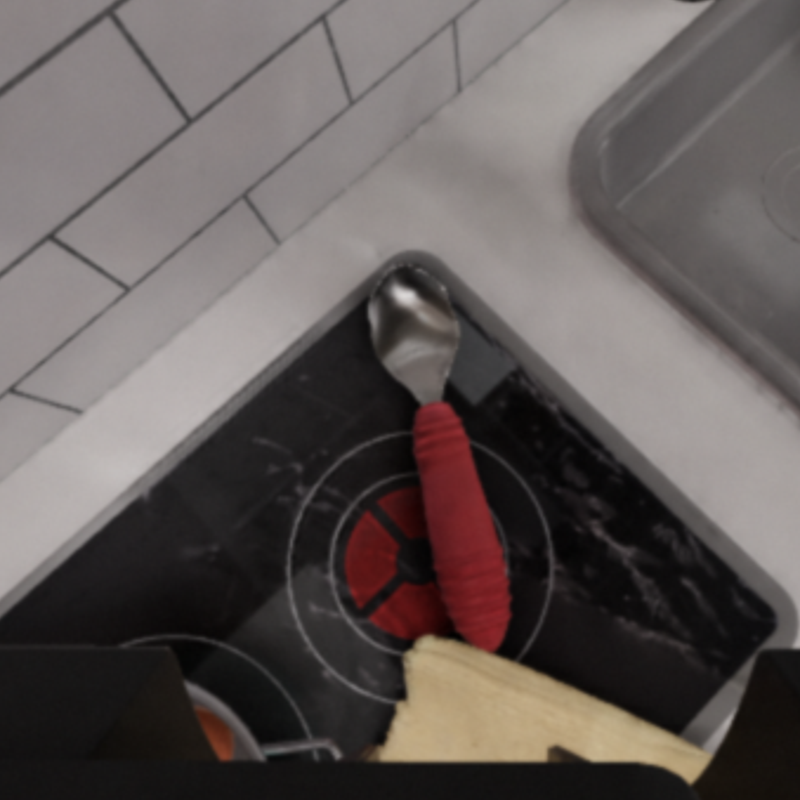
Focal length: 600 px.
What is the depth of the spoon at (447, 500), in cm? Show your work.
Actual size ≈ 13.5 cm
Endpoints: (401, 262), (477, 648)
Apparent size = √((477 − 401)² + (648 − 262)²) = 393 px
Distance = focal length × actual size / apparent size = 600 × 13.5 / 393 = 20.6 cm
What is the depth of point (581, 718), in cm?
18.7
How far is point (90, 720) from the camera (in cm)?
4.2
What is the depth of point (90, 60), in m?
0.137
